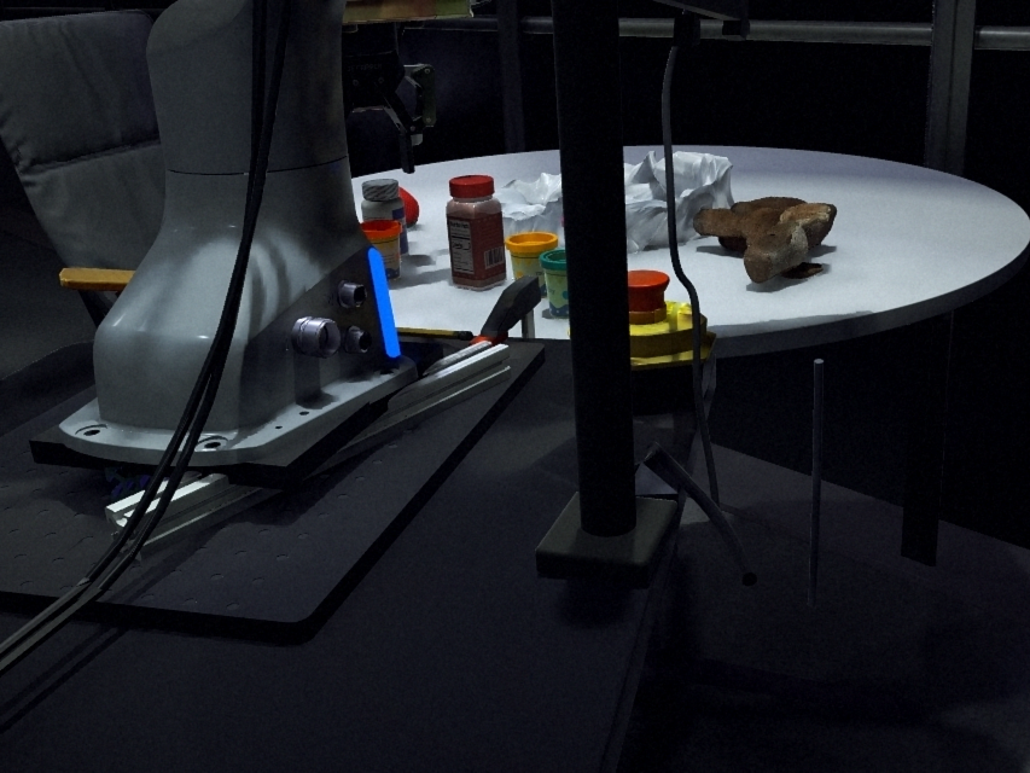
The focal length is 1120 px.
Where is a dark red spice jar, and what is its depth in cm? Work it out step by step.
Location: (472, 238)
Edge pixels: (472, 198), (479, 289)
Apparent size = sqrt((479 - 472)^2 + (289 - 198)^2) = 91 px
Real size ≈ 9.0 cm
Distance = focal length * real size / apparent size = 1120 * 9.0 / 91 = 110.8 cm
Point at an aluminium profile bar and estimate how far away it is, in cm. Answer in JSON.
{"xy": [454, 387], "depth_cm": 77.0}
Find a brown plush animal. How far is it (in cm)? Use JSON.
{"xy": [784, 221], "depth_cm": 109.2}
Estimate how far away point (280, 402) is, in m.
0.650
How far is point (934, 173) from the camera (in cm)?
157.4
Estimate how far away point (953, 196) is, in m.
1.433
